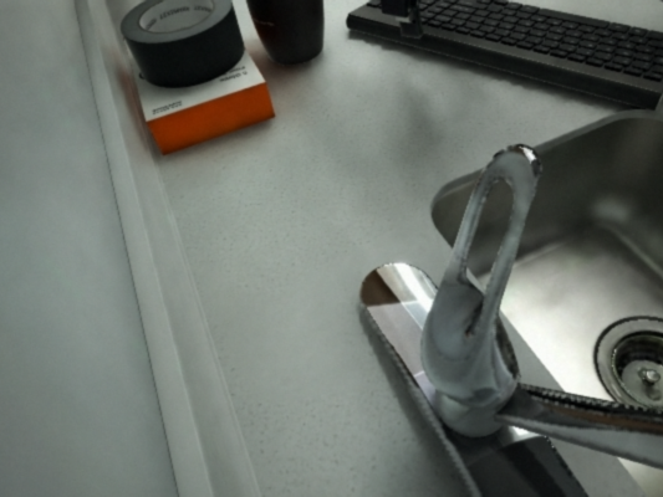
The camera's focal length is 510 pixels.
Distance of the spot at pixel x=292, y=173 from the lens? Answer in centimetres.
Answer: 49.0 cm
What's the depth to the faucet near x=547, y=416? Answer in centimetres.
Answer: 24.8 cm
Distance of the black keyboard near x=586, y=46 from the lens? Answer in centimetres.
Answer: 52.3 cm
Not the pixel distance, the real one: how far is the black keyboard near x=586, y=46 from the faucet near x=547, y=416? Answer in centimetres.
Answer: 43.6 cm
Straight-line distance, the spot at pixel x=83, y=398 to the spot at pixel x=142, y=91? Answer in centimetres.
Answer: 44.1 cm
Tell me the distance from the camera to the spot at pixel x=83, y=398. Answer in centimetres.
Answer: 17.0 cm
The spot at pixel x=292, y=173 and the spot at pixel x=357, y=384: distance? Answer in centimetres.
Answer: 22.7 cm
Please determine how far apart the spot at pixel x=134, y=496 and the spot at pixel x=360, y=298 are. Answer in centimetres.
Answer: 22.3 cm
